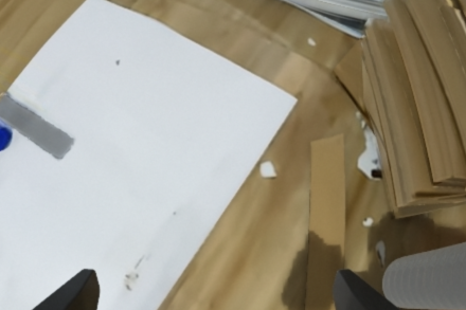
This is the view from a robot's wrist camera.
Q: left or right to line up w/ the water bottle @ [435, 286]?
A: right
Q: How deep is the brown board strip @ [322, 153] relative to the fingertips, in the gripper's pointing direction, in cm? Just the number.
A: 28.6
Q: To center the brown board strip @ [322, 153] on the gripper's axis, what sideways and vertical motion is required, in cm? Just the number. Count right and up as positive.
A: (12.3, -6.5)
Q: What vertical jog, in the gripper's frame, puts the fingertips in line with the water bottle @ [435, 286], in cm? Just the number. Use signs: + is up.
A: -10.8
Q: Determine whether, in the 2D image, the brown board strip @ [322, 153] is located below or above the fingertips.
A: above
